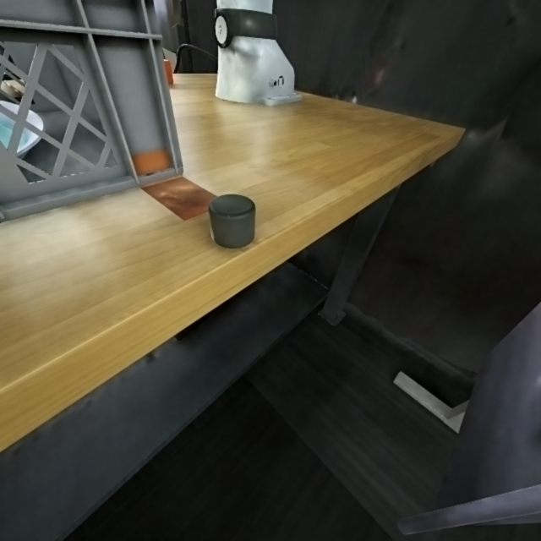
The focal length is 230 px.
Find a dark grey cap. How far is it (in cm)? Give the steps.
Location: (229, 234)
Edges: (232, 194), (232, 248)
Apparent size = 248 - 194 = 54 px
True size ~ 3.6 cm
Distance = focal length * true size / apparent size = 230 * 3.6 / 54 = 15.3 cm
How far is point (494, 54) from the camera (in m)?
0.477
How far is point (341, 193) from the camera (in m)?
0.230
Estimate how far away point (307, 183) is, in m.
0.241
